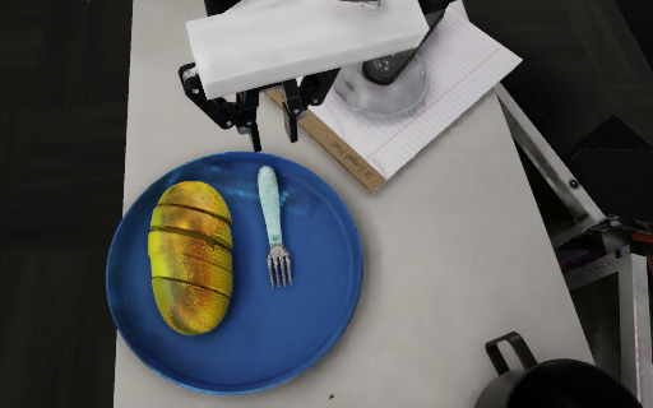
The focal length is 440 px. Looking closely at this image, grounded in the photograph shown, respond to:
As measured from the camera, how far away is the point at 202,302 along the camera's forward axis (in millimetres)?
407

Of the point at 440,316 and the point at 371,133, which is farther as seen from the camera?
the point at 371,133

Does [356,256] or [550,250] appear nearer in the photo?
[356,256]

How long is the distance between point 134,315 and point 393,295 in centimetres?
25.4

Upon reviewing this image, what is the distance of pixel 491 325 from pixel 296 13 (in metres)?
0.361

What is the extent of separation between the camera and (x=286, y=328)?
16.93 inches

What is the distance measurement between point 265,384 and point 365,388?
94mm

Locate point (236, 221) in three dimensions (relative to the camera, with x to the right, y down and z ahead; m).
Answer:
(-0.096, 0.018, 0.472)

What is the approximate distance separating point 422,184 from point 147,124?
32.8 centimetres

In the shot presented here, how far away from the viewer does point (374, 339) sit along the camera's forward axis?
43.7cm

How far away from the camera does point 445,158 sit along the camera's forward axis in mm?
533

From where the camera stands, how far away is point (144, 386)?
402 millimetres

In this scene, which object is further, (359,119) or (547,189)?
(547,189)

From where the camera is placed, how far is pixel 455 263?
1.569 feet

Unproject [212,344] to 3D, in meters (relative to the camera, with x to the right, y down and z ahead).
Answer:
(-0.107, 0.133, 0.418)

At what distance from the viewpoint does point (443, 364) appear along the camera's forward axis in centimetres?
43.3

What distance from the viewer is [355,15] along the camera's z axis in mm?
251
